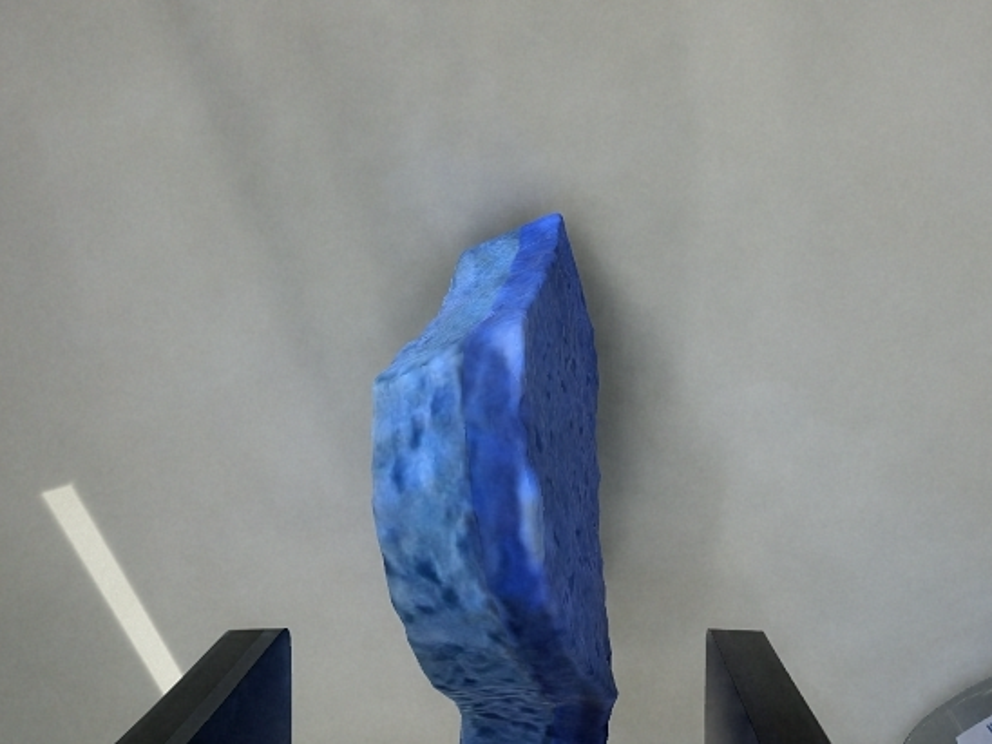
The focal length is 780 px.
1. do i go right to grab the surface at (822, 515)? (yes/no)
yes
2. From the jaws, how far left or right is the surface at (672, 183) in cm?
right 3.0
3. To get the tool pointing straight at the surface at (667, 283), which way do I go and by how much in cm?
right 3.0 and up 5.4
4. In this camera frame, is the surface at (672, 183) above or below where the gripper is pointing, i.e. should it move up or down?
up
5. Depth estimate for the surface at (667, 283), please. (Unit: cm)
16.0
6. What's the depth of the surface at (672, 183) in this frame in cm?
15.2
